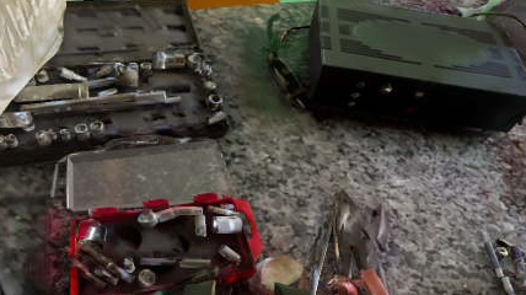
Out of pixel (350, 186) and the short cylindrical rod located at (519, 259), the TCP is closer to pixel (350, 186).
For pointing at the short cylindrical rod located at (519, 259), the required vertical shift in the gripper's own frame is down.
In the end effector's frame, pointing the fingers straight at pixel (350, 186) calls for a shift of 4.9 inches to the right and 1.4 inches up.
